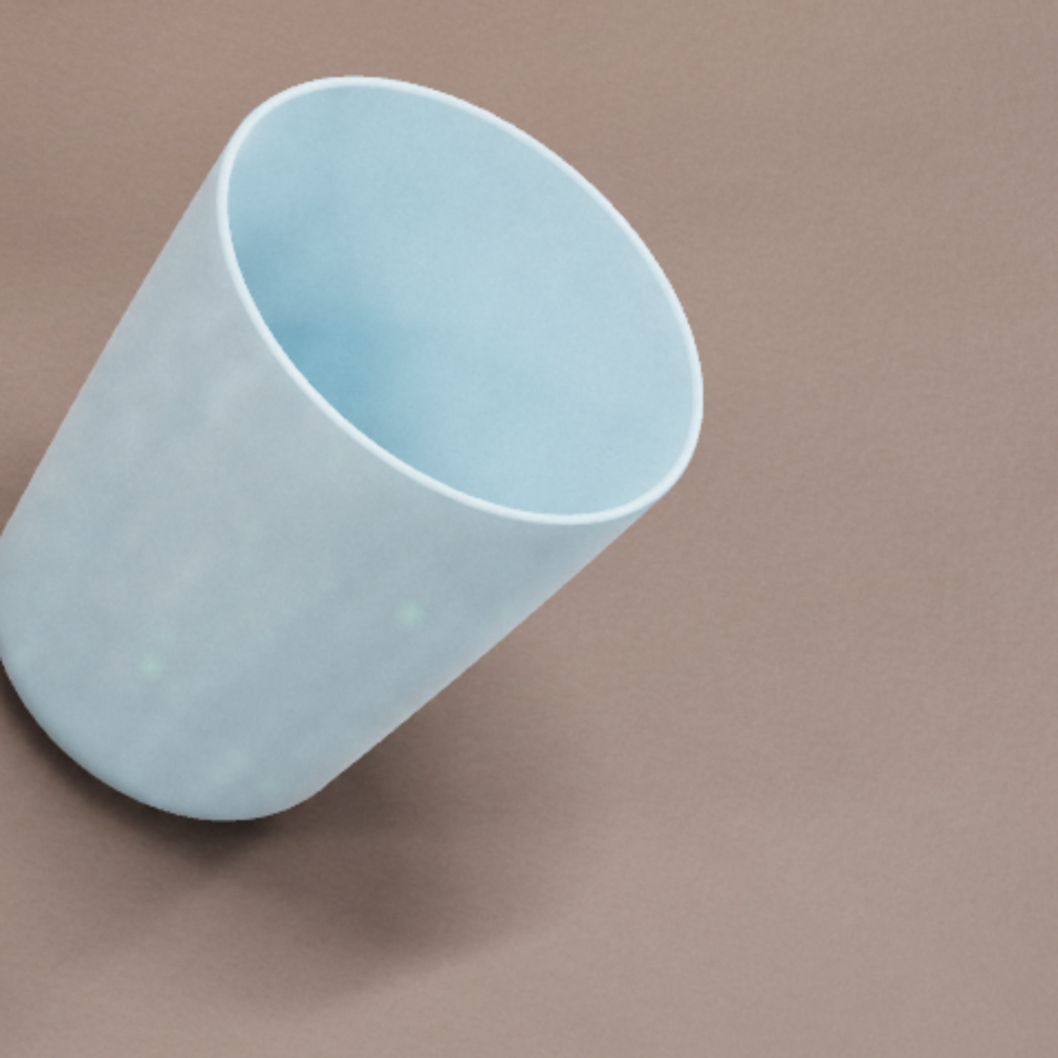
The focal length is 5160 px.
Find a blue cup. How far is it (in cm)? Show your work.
Location: (303, 468)
Endpoints: (38, 722), (583, 177)
Apparent size = √((583 − 38)² + (722 − 177)²) = 771 px
Real size ≈ 10.1 cm
Distance = focal length × real size / apparent size = 5160 × 10.1 / 771 = 67.6 cm
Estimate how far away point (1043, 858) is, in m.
0.776
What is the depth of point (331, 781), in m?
0.708
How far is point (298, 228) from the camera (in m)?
0.682
